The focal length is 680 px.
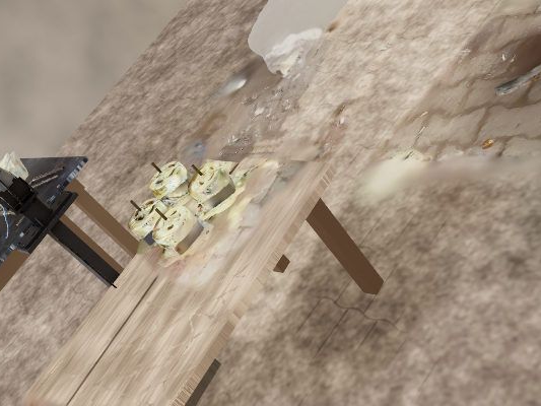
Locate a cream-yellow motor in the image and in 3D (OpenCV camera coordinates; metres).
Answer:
(219, 195), at (-0.138, -0.021, 1.824)

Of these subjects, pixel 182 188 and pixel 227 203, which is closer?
pixel 227 203

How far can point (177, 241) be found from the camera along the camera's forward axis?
1.749m

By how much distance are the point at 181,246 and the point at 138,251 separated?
0.213 m

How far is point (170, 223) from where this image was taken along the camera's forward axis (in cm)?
177.0

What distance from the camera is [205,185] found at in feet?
5.929

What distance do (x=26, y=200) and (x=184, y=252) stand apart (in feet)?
1.478

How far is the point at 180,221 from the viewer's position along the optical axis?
175.3 cm

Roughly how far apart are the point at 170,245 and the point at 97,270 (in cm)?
31.4

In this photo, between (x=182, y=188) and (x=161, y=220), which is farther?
(x=182, y=188)

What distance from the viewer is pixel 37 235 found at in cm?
180.3

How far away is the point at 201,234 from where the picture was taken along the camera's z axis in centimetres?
178.4

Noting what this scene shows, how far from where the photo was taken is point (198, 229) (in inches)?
70.22

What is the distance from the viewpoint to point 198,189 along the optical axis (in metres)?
1.814

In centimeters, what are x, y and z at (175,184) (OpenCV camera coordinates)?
(-27.8, -5.4, 195.8)

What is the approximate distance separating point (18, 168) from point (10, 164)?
0.116 feet

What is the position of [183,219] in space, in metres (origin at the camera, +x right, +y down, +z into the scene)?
(-0.228, 0.044, 1.753)
